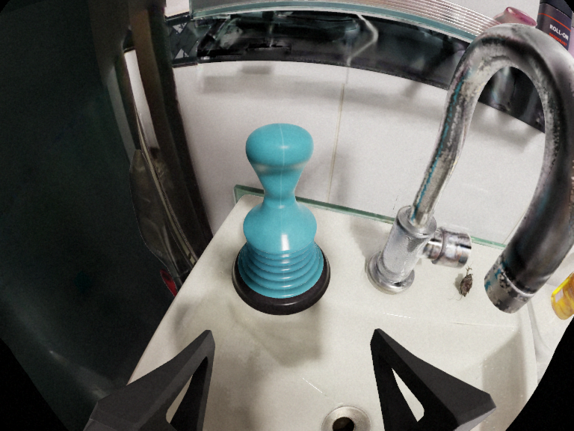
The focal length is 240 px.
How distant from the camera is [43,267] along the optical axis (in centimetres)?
22.7

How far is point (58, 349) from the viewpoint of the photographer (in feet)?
0.787

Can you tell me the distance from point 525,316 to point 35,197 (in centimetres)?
65.2

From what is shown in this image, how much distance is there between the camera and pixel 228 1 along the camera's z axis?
131 millimetres

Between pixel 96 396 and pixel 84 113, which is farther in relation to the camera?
pixel 96 396

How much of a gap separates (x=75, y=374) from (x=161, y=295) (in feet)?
1.015

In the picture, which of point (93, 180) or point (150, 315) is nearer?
point (93, 180)

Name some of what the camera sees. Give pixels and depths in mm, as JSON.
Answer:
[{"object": "chrome gooseneck tap", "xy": [529, 253], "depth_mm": 41}, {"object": "silver round tap knob", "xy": [453, 251], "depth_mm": 167}, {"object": "teal plunger", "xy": [284, 253], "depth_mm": 172}]

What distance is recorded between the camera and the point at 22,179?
0.178 metres

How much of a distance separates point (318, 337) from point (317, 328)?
1.2cm

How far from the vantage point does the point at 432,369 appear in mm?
70

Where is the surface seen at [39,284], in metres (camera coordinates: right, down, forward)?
(-0.376, 0.105, 0.219)

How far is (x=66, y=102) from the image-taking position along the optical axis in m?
0.217

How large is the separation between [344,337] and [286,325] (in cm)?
6.1

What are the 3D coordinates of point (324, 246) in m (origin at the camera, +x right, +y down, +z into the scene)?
(0.041, 0.034, 0.261)

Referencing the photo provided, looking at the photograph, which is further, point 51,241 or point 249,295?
point 51,241

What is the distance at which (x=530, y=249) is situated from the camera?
0.041 meters

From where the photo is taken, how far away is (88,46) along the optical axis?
21.1 centimetres
